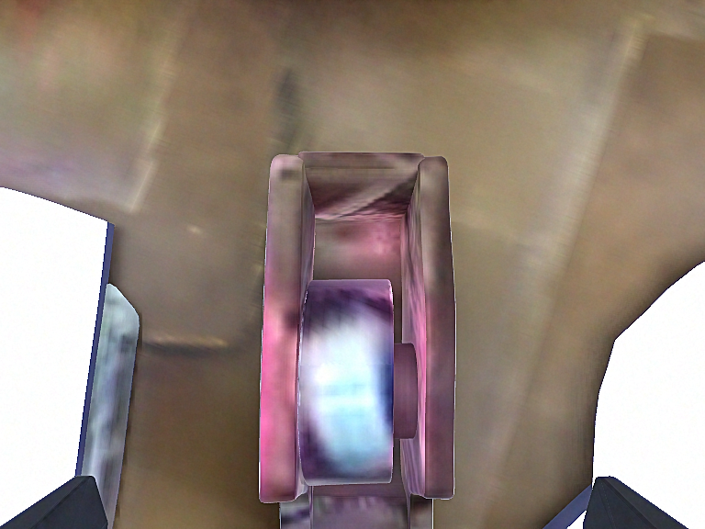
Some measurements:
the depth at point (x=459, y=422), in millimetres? 193 millimetres
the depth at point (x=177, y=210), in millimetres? 205 millimetres
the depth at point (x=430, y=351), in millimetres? 122 millimetres
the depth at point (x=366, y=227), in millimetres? 182 millimetres
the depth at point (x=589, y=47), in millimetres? 213 millimetres
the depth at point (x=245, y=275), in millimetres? 201 millimetres
